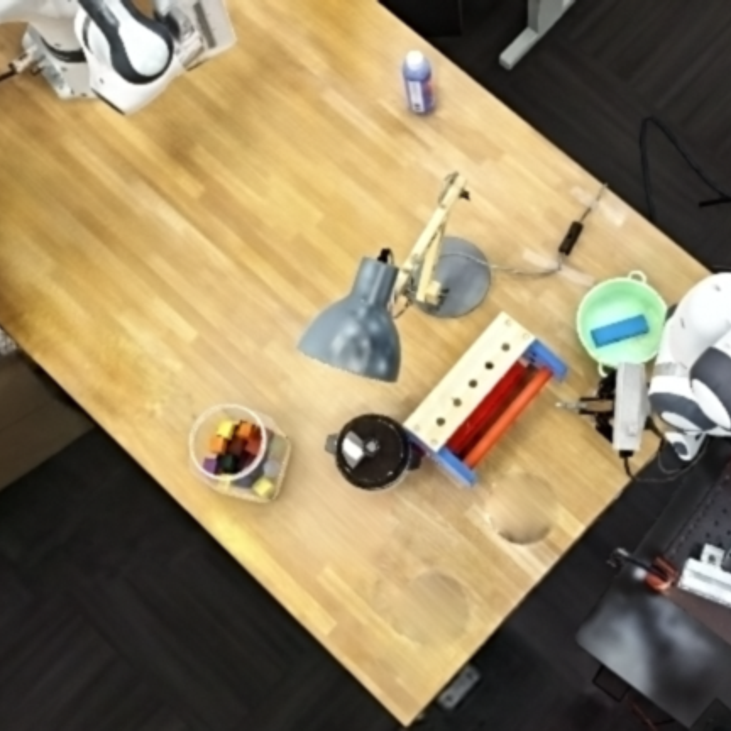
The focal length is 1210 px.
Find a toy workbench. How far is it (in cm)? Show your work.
Location: (491, 381)
Endpoints: (434, 460), (536, 340)
Apparent span = sqrt((536 - 434)**2 + (460 - 340)**2) = 157 px
Real span ~ 25.5 cm
Distance from the camera = focal length * real span / apparent span = 1210 * 25.5 / 157 = 196.5 cm
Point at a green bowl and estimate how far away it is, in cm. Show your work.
Location: (623, 291)
Endpoints: (582, 342), (663, 302)
Apparent span = sqrt((663 - 582)**2 + (342 - 302)**2) = 90 px
Real span ~ 15.2 cm
Distance from the camera = focal length * real span / apparent span = 1210 * 15.2 / 90 = 204.4 cm
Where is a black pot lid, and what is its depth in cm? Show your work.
Location: (362, 459)
Endpoints: (345, 477), (399, 424)
Apparent span = sqrt((399 - 345)**2 + (477 - 424)**2) = 76 px
Real span ~ 12.3 cm
Distance from the camera = focal length * real span / apparent span = 1210 * 12.3 / 76 = 195.8 cm
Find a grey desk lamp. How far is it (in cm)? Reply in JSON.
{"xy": [444, 291], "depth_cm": 203.5}
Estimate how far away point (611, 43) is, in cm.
307.2
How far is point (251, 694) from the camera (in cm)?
268.2
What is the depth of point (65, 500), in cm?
281.7
